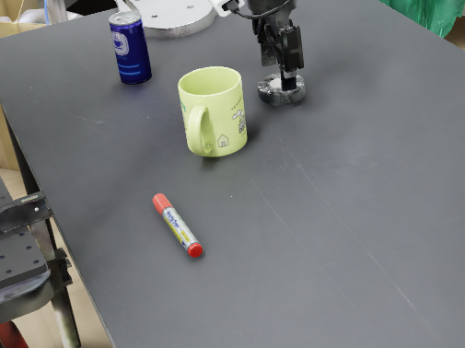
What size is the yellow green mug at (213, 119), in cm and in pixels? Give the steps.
Physical span ≈ 12.6 cm
Edge pixels: (207, 67), (218, 156)
Span in pixels = √((218 - 207)² + (156 - 67)²) = 90 px
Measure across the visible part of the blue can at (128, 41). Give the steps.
Physical span ≈ 11.6 cm
Edge pixels: (123, 11), (137, 83)
Span in pixels = √((137 - 123)² + (83 - 11)²) = 73 px
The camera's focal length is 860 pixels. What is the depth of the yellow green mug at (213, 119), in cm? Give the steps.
Distance = focal length × physical span / span in pixels = 860 × 12.6 / 90 = 120.4 cm
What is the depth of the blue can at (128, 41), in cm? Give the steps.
Distance = focal length × physical span / span in pixels = 860 × 11.6 / 73 = 136.7 cm
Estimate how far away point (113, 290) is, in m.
0.964
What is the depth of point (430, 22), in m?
1.702
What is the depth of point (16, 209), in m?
0.942
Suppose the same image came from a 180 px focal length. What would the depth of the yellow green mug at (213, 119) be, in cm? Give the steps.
Distance = focal length × physical span / span in pixels = 180 × 12.6 / 90 = 25.2 cm
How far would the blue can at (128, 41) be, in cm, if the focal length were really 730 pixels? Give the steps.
Distance = focal length × physical span / span in pixels = 730 × 11.6 / 73 = 116.0 cm
